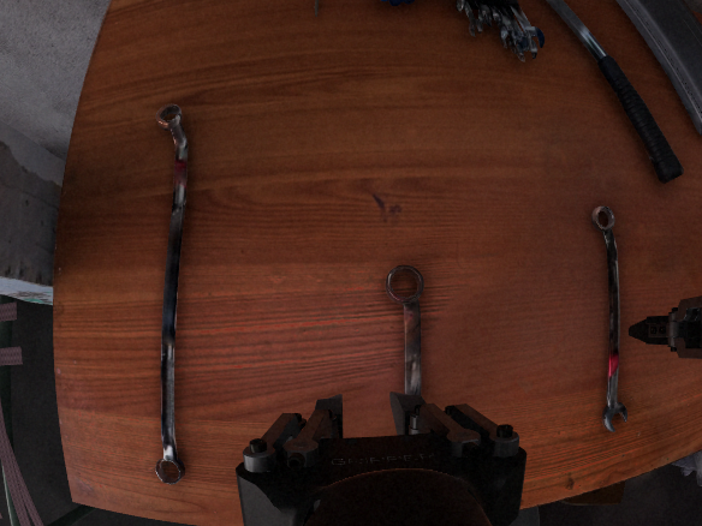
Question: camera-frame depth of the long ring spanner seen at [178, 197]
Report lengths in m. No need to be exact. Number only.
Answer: 0.30

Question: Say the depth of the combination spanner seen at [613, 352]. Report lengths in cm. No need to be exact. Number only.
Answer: 28

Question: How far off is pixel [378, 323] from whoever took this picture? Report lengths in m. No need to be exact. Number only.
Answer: 0.29

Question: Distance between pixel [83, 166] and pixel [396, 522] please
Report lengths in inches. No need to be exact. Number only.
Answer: 15

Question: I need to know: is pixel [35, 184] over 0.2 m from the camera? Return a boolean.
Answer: True

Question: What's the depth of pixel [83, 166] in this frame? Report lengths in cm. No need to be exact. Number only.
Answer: 31

